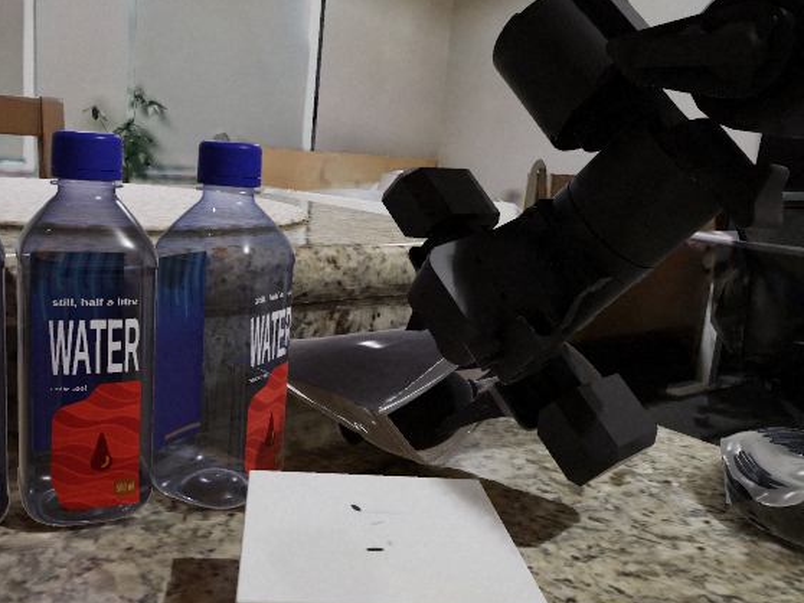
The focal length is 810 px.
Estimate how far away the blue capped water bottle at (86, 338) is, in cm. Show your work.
Physical size: about 15.6 cm
Opposite edges: (85, 180), (89, 523)
Apparent size = sqrt((89 - 85)^2 + (523 - 180)^2) = 343 px
Depth = focal length * physical size / apparent size = 810 * 15.6 / 343 = 36.8 cm
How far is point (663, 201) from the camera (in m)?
0.35
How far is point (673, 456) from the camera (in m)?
0.53
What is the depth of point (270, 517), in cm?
30.3
